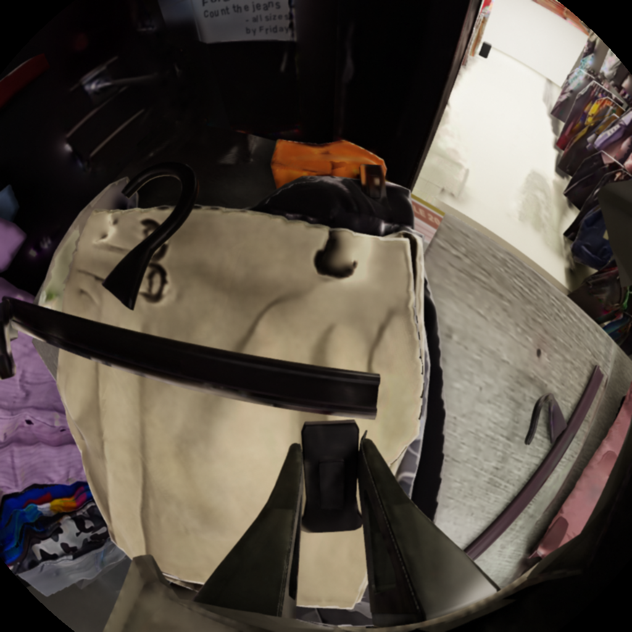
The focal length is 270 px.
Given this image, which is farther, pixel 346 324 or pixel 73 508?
pixel 73 508

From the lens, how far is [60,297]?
221mm

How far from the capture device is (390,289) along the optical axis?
0.206m

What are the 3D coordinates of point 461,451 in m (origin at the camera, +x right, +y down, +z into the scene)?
(0.139, 0.130, 0.215)

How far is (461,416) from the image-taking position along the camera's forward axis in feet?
0.737

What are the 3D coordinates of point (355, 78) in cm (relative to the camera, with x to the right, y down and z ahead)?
(3.8, -23.0, 19.2)

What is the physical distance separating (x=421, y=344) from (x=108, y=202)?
1.209 ft

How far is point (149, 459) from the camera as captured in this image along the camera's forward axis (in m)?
0.182

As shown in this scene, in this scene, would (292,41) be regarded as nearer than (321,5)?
No

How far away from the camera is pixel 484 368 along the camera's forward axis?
0.776 ft

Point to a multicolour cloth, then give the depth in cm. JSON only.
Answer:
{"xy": [70, 505], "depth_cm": 30.2}

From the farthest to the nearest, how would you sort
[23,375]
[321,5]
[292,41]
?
[23,375] > [292,41] > [321,5]

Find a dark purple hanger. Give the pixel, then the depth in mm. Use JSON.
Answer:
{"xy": [558, 426], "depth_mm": 207}

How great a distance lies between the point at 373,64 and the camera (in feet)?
0.557

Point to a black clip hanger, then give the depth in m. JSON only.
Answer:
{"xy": [361, 400], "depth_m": 0.120}

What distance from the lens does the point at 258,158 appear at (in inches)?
12.32

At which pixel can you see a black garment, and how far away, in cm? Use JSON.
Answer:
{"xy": [360, 199], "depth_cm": 20.4}

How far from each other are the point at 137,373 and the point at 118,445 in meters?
0.149

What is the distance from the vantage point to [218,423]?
0.656 feet

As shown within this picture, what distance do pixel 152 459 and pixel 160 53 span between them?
2.488 ft

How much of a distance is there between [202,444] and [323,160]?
0.932 feet
